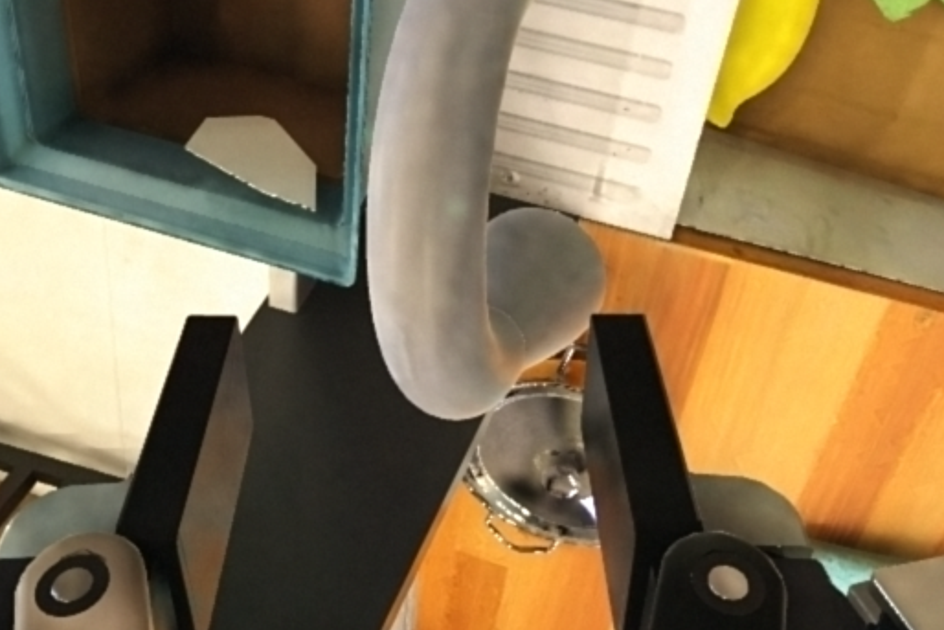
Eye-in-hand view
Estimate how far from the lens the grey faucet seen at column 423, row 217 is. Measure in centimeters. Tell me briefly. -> I'd estimate 15.9 centimetres.
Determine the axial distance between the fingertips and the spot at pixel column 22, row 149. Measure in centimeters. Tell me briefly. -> 11.5 centimetres ahead.
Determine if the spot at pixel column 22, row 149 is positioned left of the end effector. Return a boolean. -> True
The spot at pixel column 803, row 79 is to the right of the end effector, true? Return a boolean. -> True
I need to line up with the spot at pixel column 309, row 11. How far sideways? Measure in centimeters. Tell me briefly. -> That's 3.4 centimetres left.
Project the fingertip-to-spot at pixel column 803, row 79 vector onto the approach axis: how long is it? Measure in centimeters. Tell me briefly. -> About 30.0 centimetres, forward only.
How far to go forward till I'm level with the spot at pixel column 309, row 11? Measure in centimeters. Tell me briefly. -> Approximately 14.8 centimetres.
